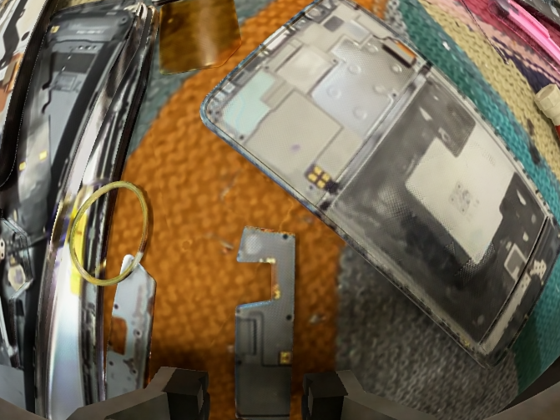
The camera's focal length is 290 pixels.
Which one is closer up, the point at x=70, y=198 or the pink utility knife at x=544, y=44? The point at x=70, y=198.
Let me know the depth of the red screwdriver at x=557, y=112. Measure in cm. Approximately 9 centimeters.
How far off is the point at x=274, y=177 from whoever took this picture? Measure in cm. Approximately 8 centimeters.
